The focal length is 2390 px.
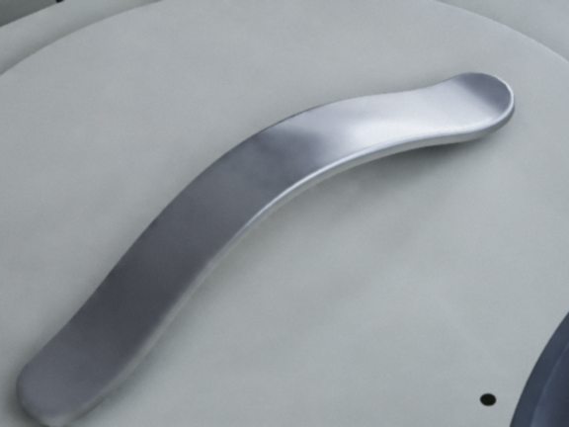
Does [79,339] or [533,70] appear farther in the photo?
[533,70]

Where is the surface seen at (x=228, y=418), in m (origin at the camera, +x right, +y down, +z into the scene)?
(-0.013, 0.048, 0.559)

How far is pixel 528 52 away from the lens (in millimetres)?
643

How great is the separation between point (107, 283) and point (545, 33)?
0.524 feet

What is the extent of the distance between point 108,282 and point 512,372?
99mm

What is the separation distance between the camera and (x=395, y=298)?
1.911 ft

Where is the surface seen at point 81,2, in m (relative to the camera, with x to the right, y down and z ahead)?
(-0.058, -0.060, 0.679)

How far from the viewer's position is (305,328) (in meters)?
0.577

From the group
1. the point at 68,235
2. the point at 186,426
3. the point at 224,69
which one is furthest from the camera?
the point at 224,69

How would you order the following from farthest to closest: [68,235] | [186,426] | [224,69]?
[224,69] → [68,235] → [186,426]

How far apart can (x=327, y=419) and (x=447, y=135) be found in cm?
8.8

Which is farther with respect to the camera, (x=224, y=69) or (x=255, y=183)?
(x=224, y=69)

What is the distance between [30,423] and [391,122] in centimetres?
11.8

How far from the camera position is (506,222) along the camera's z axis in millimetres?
599

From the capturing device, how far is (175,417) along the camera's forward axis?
0.560 m

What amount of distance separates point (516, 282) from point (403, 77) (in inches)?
3.13

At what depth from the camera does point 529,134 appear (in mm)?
621

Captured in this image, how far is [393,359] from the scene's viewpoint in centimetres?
56.9

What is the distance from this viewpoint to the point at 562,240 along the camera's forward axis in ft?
1.948

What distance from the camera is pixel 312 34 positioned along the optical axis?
65.2 cm

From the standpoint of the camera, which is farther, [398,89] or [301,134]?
[398,89]

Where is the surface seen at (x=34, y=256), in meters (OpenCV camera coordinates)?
(-0.063, 0.011, 0.598)

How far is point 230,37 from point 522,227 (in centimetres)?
10.6
